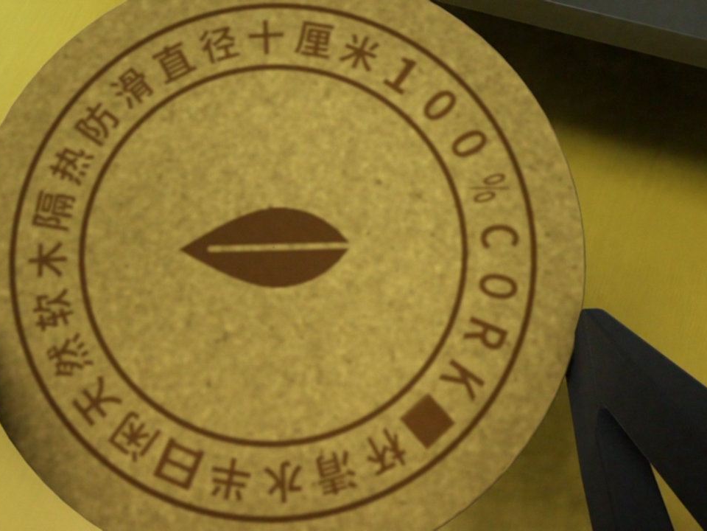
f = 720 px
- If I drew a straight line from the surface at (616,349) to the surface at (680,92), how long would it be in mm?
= 336
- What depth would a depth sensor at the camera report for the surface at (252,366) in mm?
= 110
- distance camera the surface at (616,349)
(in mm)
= 95
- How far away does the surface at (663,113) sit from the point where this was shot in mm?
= 381
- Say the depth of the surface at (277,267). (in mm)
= 113
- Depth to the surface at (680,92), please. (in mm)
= 383
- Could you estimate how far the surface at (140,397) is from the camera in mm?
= 109
